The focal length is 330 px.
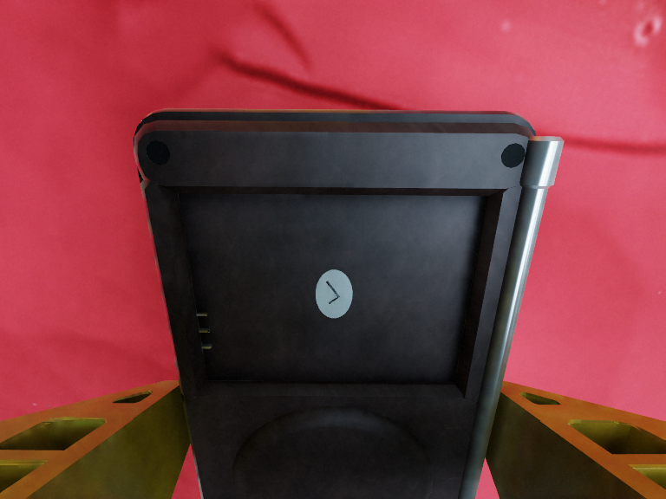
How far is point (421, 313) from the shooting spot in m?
0.066

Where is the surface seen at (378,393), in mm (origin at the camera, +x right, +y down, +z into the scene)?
(10, 30, 69)

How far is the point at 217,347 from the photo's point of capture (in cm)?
6.9

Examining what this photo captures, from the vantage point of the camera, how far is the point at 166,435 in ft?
0.227

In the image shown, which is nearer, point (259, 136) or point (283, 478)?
point (259, 136)

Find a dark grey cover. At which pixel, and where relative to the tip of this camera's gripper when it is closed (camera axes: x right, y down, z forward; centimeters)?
[292,281], offset (-0.8, -3.0, -1.7)

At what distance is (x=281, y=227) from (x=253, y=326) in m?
0.022

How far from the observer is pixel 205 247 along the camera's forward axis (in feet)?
0.202

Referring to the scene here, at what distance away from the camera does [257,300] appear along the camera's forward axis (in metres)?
0.065

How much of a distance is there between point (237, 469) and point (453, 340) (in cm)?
5.6

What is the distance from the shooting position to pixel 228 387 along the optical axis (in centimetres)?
6.9

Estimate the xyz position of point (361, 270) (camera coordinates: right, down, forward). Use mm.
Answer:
(5, 4, 63)

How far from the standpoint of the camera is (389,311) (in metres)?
0.066

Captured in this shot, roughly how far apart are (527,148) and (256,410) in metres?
0.071

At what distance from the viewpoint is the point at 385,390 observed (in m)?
0.069

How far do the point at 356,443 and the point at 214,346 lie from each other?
36 millimetres

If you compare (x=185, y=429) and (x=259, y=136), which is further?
(x=185, y=429)
